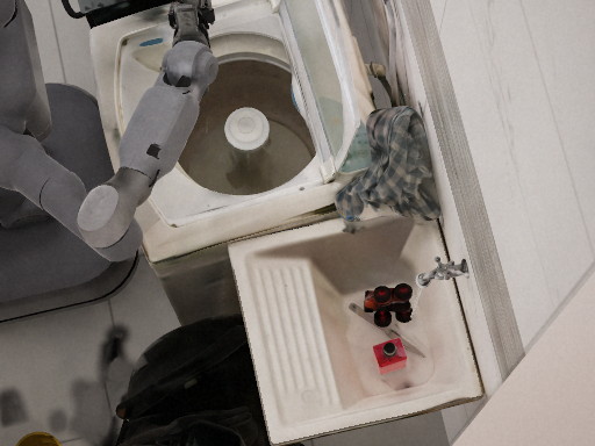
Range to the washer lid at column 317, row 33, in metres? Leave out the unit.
2.90
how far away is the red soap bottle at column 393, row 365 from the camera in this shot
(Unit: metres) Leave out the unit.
3.15
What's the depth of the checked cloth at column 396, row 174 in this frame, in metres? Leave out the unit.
2.95
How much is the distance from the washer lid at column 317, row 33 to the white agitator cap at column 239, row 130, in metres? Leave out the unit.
0.42
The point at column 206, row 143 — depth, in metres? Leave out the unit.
3.67
